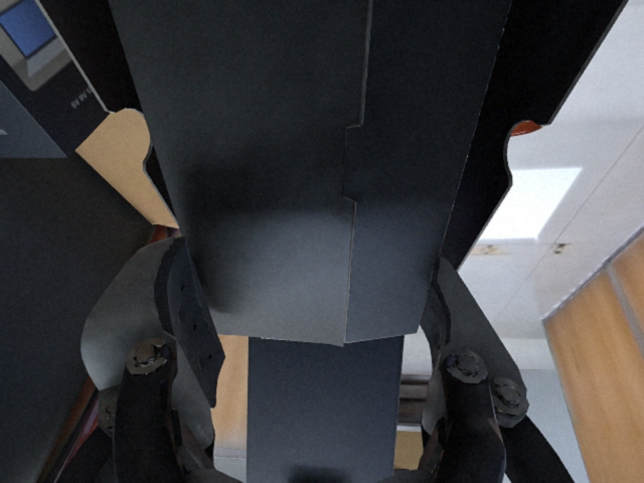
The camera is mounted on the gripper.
camera to point (353, 36) distance pls
a. 75 mm b. 155 mm
Answer: a.
camera to point (281, 35) distance pls
a. 38 mm b. 76 mm
Answer: b.
camera to point (335, 214) distance pls
a. 50 mm b. 72 mm c. 150 mm d. 104 mm
Answer: d.
camera to point (310, 282) distance pls
a. 65 mm b. 18 mm c. 124 mm d. 34 mm
Answer: c.
